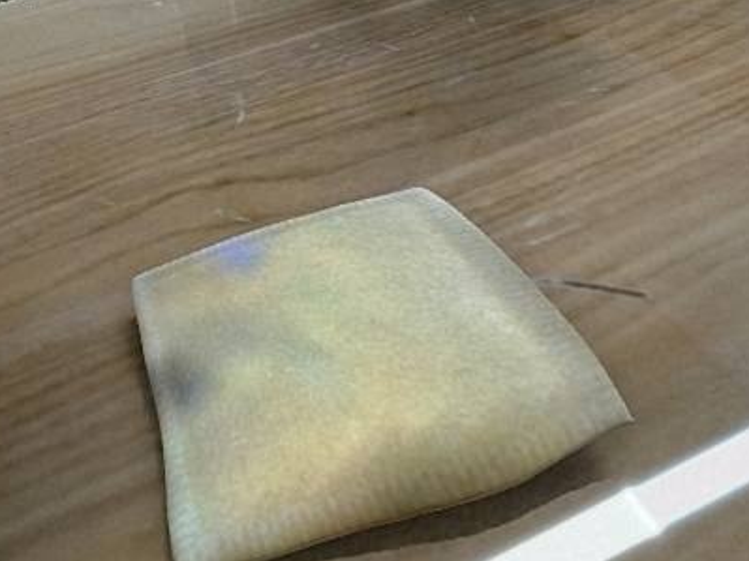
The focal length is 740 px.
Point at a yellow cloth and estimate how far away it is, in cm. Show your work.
Location: (282, 381)
Opposite edges: (159, 424), (555, 309)
Size in the image = √((555 − 159)² + (424 − 309)²) = 412 px
Actual size ≈ 10.0 cm
Distance from the camera = focal length × actual size / size in the image = 740 × 10.0 / 412 = 18.0 cm
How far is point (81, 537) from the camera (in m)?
0.168
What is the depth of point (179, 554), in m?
0.157
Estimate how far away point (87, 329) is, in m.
0.212
